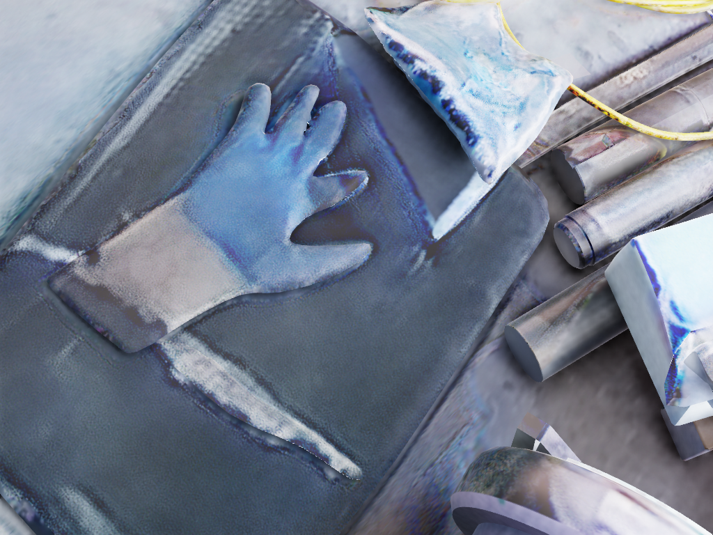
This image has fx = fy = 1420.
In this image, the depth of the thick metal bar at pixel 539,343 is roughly 1063mm.
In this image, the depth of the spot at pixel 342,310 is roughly 1093mm.
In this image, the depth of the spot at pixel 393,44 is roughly 1118mm.
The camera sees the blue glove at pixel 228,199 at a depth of 1101mm.
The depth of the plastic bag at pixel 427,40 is 1114mm.
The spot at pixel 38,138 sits 1127mm from the camera.
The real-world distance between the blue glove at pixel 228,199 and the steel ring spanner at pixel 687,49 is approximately 405mm.
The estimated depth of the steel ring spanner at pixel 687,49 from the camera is 1183mm.
